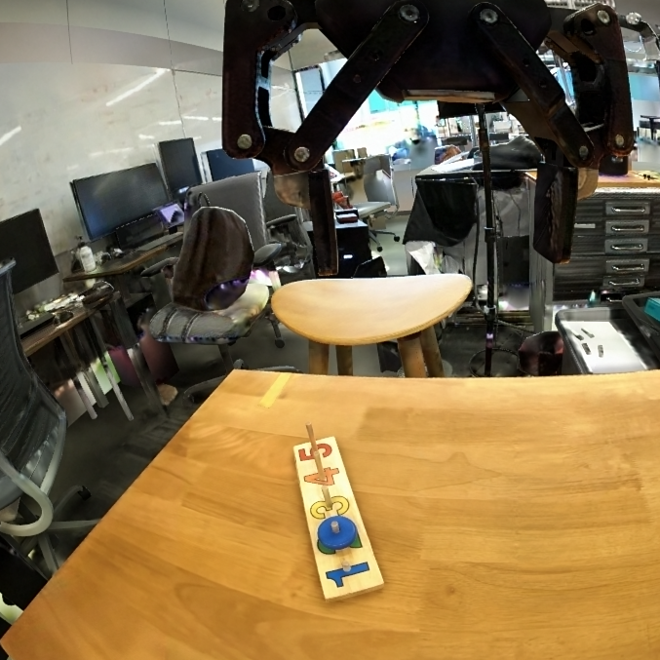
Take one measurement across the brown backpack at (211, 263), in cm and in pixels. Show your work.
Physical span ≈ 43.6 cm
Edge pixels: (190, 307), (236, 213)
Span in the image = √((236 − 190)² + (307 − 213)²) = 105 px
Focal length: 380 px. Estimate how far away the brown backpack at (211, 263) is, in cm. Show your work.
Distance from the camera = focal length × physical span / span in the image = 380 × 43.6 / 105 = 157.8 cm
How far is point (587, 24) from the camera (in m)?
0.090
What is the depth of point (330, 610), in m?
0.255
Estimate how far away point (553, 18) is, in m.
0.095
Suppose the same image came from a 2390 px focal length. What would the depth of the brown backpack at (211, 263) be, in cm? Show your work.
Distance from the camera = focal length × physical span / span in the image = 2390 × 43.6 / 105 = 992.4 cm
